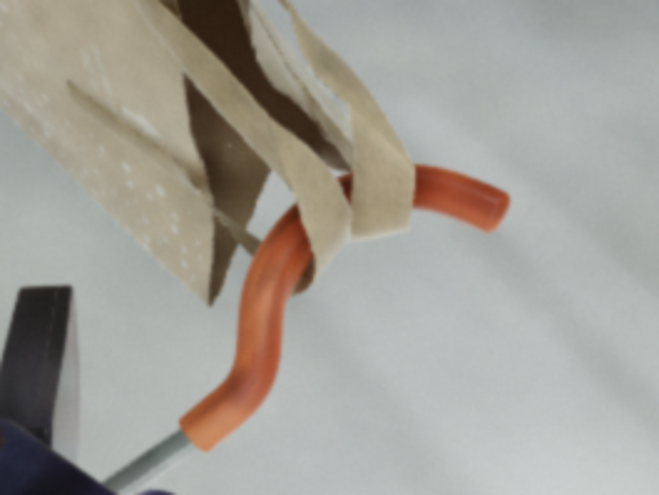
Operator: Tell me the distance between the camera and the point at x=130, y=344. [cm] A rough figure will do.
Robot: 75 cm.
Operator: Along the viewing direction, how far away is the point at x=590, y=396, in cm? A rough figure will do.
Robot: 86 cm.
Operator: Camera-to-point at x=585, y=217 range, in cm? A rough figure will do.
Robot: 100 cm.
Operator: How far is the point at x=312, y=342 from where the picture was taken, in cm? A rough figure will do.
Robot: 81 cm.
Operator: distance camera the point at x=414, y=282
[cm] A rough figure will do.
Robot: 88 cm.
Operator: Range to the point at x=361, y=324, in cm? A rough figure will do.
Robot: 83 cm.
